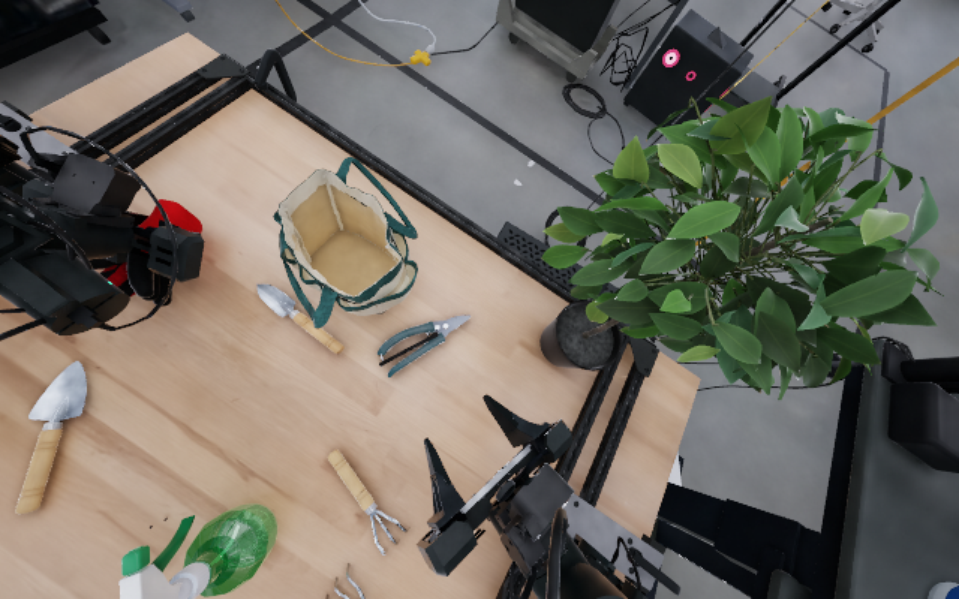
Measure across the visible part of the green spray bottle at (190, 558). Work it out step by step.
Actual size: about 15.5 cm
Endpoints: (121, 574), (275, 540)
Apparent size = sqrt((275 - 121)^2 + (574 - 540)^2) = 158 px
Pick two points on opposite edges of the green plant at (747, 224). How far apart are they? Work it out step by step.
Actual size: about 17.9 cm
Endpoints: (725, 377), (766, 97)
Apparent size = sqrt((766 - 725)^2 + (377 - 97)^2) = 283 px
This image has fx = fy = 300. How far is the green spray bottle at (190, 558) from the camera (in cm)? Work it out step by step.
Depth = focal length * actual size / apparent size = 300 * 15.5 / 158 = 29.4 cm
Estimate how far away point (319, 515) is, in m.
0.42
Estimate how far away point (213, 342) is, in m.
0.45
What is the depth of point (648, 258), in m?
0.18
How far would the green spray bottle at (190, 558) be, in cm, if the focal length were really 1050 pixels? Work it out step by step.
Depth = focal length * actual size / apparent size = 1050 * 15.5 / 158 = 103.0 cm
